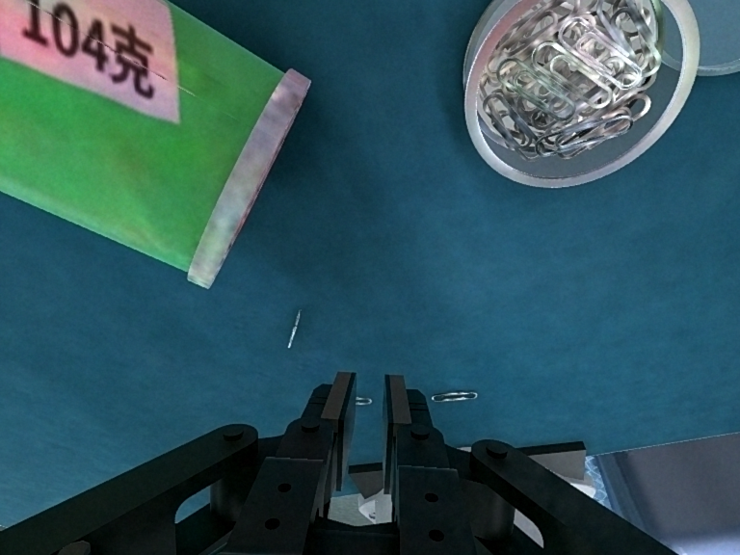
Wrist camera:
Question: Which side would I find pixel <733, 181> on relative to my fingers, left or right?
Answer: Right.

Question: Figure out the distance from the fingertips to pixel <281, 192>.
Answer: About 9.3 centimeters.

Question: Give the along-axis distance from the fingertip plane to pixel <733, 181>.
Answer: About 3.8 centimeters.

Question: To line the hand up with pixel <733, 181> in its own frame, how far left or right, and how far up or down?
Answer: Right: 14.3 centimeters, up: 7.9 centimeters.

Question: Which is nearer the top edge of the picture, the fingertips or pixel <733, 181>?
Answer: Pixel <733, 181>.

